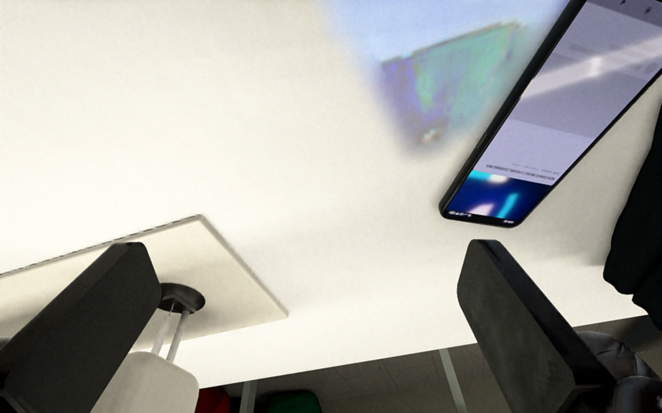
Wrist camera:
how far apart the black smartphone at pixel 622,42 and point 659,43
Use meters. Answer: 0.021
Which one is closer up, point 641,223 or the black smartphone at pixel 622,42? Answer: black smartphone at pixel 622,42
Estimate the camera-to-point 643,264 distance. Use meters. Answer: 0.259
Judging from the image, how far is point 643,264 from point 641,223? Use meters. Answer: 0.045
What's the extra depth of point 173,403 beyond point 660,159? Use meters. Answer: 0.032
